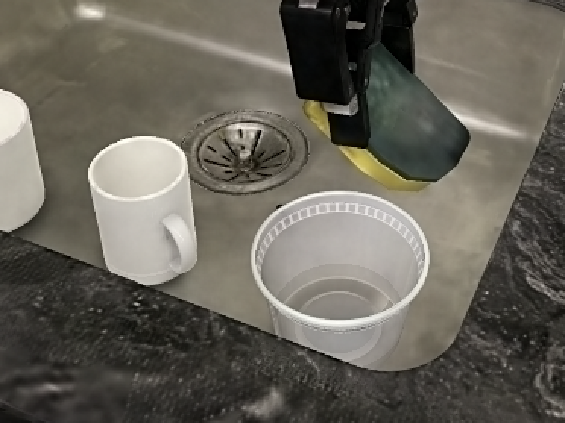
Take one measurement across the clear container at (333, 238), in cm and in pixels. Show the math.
True span ~ 11.5 cm
Edges: (253, 238), (413, 298)
Span in pixels = sqrt((413 - 253)**2 + (298 - 238)**2) = 171 px
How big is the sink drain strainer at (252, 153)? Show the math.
True span ~ 8.1 cm
Edges: (199, 153), (290, 153)
Span in pixels = 290 - 199 = 91 px
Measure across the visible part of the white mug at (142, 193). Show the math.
True span ~ 10.8 cm
Edges: (131, 138), (160, 283)
Span in pixels = sqrt((160 - 131)**2 + (283 - 138)**2) = 148 px
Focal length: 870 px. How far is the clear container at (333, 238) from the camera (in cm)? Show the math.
Depth = focal length * true span / span in pixels = 870 * 11.5 / 171 = 58.5 cm
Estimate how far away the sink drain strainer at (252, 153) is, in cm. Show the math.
Depth = focal length * true span / span in pixels = 870 * 8.1 / 91 = 77.4 cm
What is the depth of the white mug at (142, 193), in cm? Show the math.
Depth = focal length * true span / span in pixels = 870 * 10.8 / 148 = 63.5 cm
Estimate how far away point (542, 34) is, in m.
0.736
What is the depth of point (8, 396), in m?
0.405
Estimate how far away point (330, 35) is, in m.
0.406
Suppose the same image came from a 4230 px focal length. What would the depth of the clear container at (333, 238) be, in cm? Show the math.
Depth = focal length * true span / span in pixels = 4230 * 11.5 / 171 = 284.5 cm
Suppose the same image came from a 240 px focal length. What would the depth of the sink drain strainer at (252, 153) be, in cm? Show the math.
Depth = focal length * true span / span in pixels = 240 * 8.1 / 91 = 21.4 cm
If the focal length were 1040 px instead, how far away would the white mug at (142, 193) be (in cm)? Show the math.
Depth = focal length * true span / span in pixels = 1040 * 10.8 / 148 = 75.9 cm
